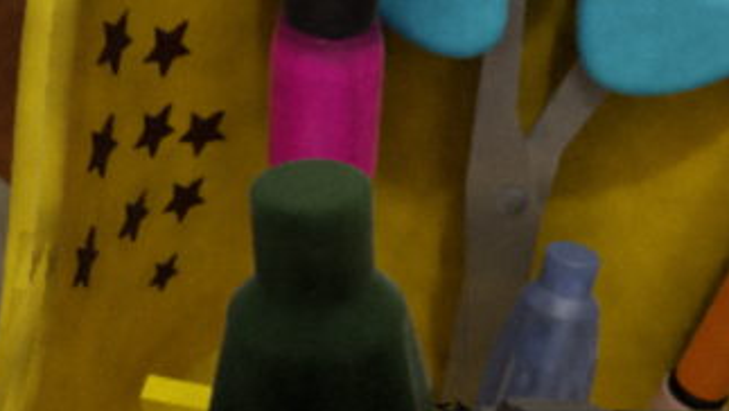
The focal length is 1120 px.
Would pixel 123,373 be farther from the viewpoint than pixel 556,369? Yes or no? Yes
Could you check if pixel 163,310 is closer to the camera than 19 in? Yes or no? Yes
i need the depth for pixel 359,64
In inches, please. 5.6 in
